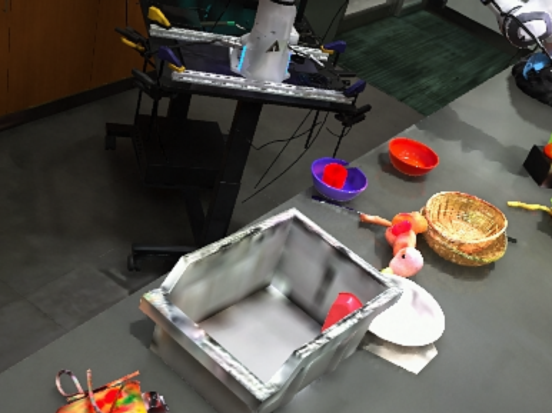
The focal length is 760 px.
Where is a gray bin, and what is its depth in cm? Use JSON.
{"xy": [242, 305], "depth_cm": 144.7}
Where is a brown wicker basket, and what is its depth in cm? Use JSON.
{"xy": [491, 255], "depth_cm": 181.2}
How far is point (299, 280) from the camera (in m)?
1.464
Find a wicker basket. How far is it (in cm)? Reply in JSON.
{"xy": [446, 205], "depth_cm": 184.8}
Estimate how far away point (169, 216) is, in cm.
308.1
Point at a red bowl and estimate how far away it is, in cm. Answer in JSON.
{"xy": [412, 152], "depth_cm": 206.8}
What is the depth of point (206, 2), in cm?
264.9
